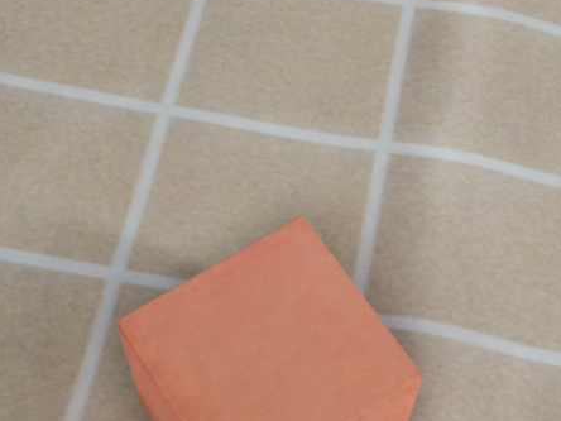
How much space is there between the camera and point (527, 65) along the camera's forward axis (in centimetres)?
22.4

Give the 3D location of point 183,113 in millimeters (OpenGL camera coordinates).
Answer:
(-20, 20, -216)

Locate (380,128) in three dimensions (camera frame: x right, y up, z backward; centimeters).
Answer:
(2.1, 1.7, -21.5)

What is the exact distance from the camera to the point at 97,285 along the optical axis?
196mm

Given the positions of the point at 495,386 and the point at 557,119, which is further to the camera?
the point at 557,119

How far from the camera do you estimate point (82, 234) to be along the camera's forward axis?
0.20 metres

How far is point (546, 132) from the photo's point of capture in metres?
0.22

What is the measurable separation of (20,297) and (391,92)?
88 millimetres

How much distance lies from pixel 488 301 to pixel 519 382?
0.02 metres

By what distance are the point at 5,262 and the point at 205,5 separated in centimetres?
7.4

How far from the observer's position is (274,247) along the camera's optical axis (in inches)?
6.48

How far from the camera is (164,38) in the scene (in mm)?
225

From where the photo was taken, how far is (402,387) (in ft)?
0.50

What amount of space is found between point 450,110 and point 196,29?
5.9 cm

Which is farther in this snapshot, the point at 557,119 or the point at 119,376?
the point at 557,119

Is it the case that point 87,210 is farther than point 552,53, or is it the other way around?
point 552,53

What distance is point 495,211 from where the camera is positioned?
8.10 inches
